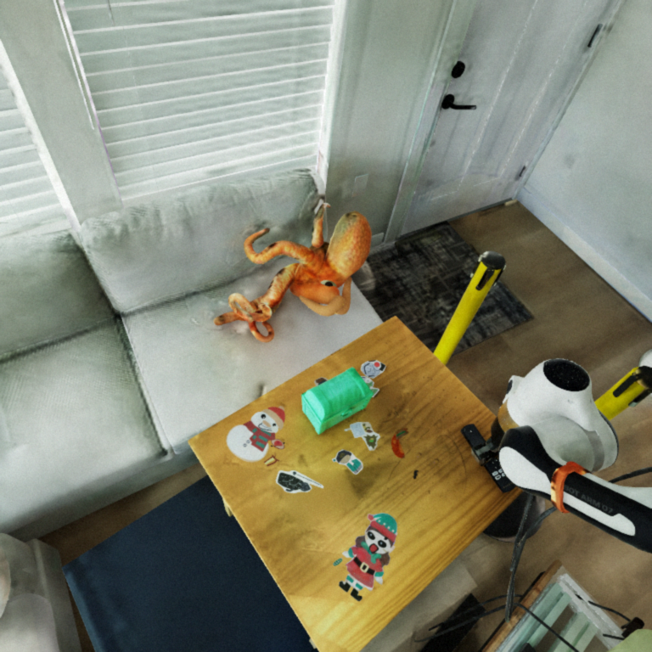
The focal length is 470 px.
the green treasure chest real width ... 148 millimeters
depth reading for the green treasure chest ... 969 millimeters
